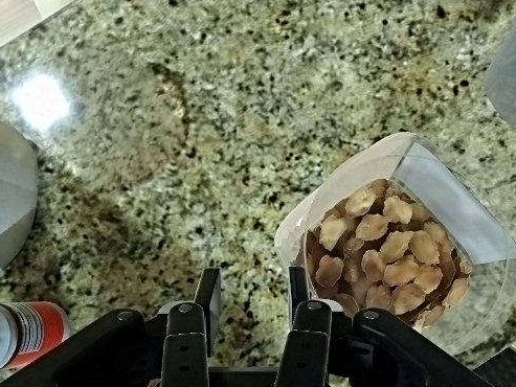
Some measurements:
(1) Let me know the depth of the walnut at column 377, row 227. Use inches.
Solution: 13.1 in.
(2) Verify: width of the walnut at column 377, row 227 > 1.7 in? Yes or no?
Solution: No.
